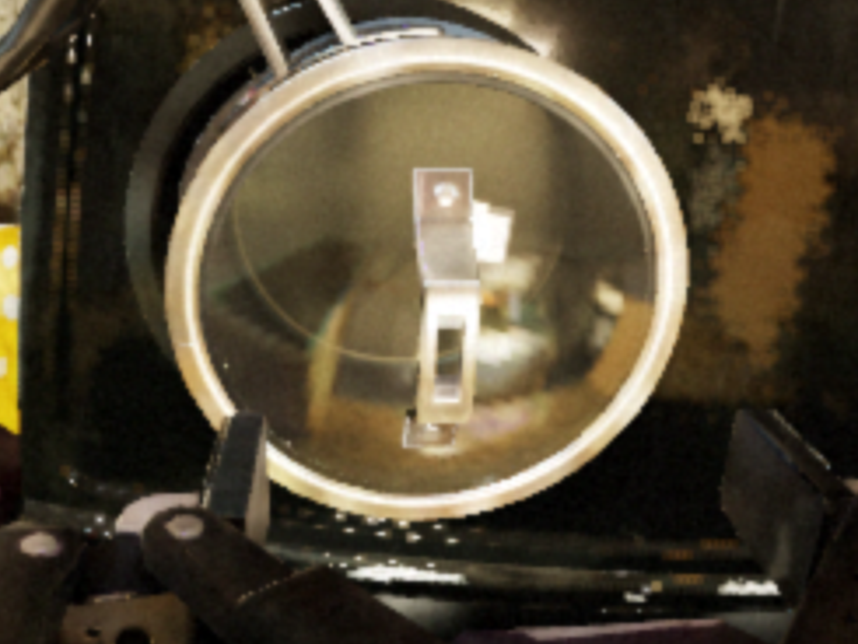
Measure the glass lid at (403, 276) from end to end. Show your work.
Physical size ≈ 17.5 cm
Endpoints: (165, 276), (685, 276)
Apparent size = 685 − 165 = 520 px
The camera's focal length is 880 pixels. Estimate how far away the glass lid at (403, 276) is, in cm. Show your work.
Distance = focal length × physical size ÷ apparent size = 880 × 17.5 ÷ 520 = 29.6 cm
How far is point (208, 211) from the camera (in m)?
0.28
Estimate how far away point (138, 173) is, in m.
0.40
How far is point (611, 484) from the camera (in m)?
0.47
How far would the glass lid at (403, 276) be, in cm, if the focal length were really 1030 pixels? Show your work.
Distance = focal length × physical size ÷ apparent size = 1030 × 17.5 ÷ 520 = 34.7 cm
